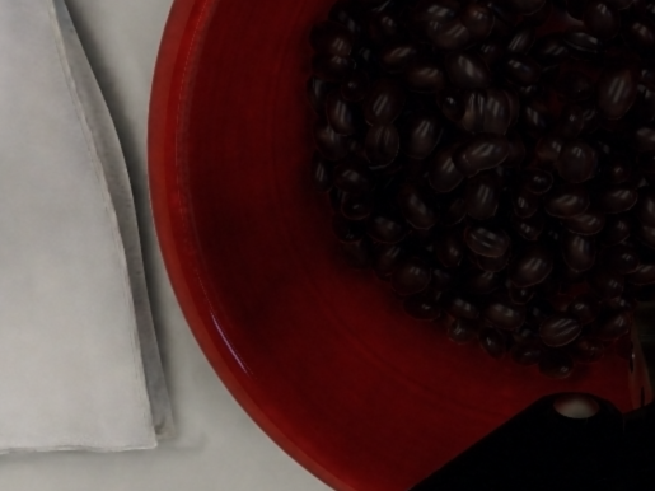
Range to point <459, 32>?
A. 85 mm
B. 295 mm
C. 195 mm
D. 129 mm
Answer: C
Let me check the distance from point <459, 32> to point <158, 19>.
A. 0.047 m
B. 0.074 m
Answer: B
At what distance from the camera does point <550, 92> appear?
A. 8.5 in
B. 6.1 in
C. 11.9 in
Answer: A
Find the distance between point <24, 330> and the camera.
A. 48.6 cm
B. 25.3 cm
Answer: B
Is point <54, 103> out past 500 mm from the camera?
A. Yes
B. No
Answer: B
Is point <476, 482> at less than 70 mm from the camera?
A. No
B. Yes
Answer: A
